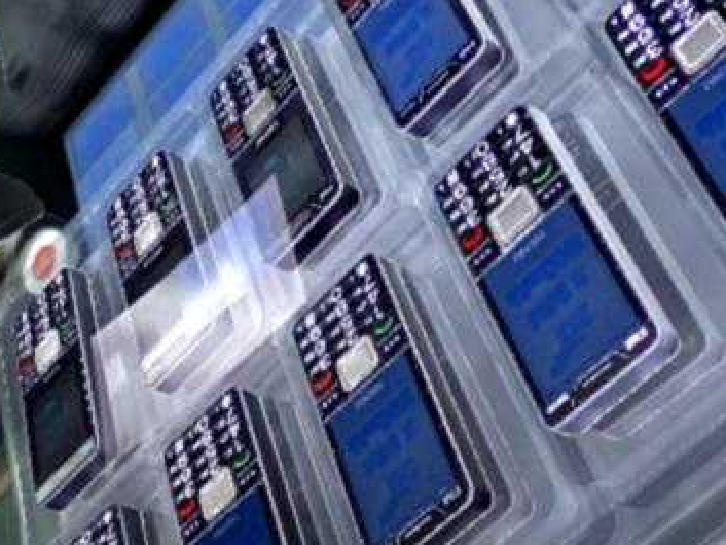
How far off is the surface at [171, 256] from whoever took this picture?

The surface at [171, 256] sits about 62.2 cm away.

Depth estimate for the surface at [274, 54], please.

61.3 cm.

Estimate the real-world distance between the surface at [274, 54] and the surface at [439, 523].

Approximately 24.6 cm.

